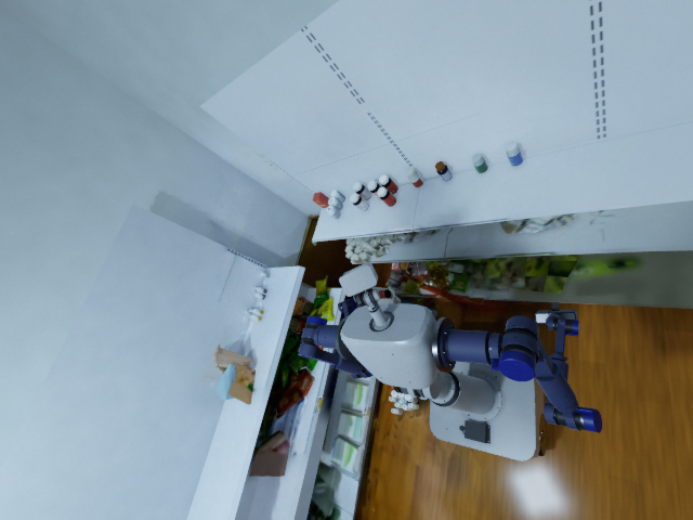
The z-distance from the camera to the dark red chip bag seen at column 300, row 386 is 6.5 ft.
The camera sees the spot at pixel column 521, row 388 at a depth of 5.3 ft.
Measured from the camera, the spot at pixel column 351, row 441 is 7.4 ft away.
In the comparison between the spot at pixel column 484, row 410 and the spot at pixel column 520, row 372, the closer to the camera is the spot at pixel column 520, row 372.
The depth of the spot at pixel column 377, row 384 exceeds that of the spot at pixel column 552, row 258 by 1.9 ft.
